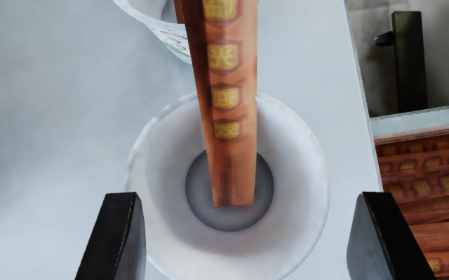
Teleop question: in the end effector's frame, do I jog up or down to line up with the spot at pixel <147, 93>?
Down
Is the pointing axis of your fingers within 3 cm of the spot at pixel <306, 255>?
No
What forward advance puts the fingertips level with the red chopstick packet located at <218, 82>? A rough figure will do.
Approximately 9 cm
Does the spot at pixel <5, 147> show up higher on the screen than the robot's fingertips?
Yes
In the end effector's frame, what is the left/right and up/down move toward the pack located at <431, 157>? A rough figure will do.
20 cm to the right, 17 cm down
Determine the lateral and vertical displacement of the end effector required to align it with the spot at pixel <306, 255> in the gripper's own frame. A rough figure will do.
3 cm to the right, 7 cm down
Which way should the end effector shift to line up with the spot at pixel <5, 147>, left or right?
Left
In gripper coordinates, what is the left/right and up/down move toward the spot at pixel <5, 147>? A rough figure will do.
16 cm to the left, 10 cm down
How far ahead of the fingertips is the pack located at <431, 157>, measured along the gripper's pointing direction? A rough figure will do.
Approximately 28 cm
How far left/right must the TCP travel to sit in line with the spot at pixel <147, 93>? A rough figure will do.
6 cm to the left
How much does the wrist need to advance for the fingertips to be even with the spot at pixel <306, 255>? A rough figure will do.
Approximately 6 cm
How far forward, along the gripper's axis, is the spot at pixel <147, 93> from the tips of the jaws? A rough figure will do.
Approximately 21 cm
